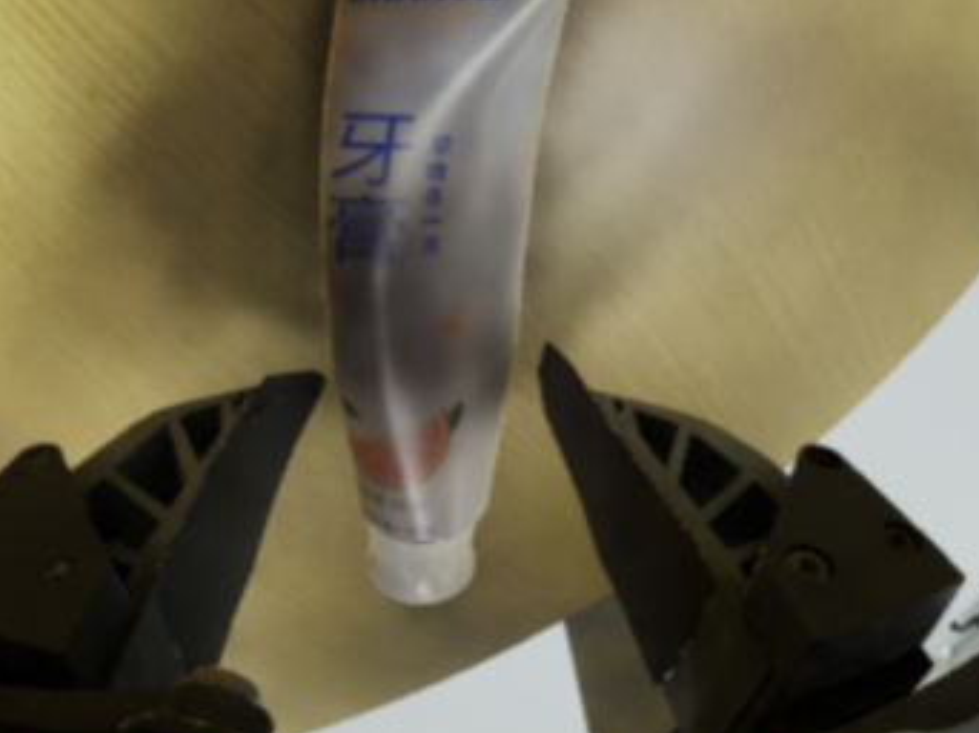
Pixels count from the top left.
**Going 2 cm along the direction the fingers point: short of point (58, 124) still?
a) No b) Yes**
a

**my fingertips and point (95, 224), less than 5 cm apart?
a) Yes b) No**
b

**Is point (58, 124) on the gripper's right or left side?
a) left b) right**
a

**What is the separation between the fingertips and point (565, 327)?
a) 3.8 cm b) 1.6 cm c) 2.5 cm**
a

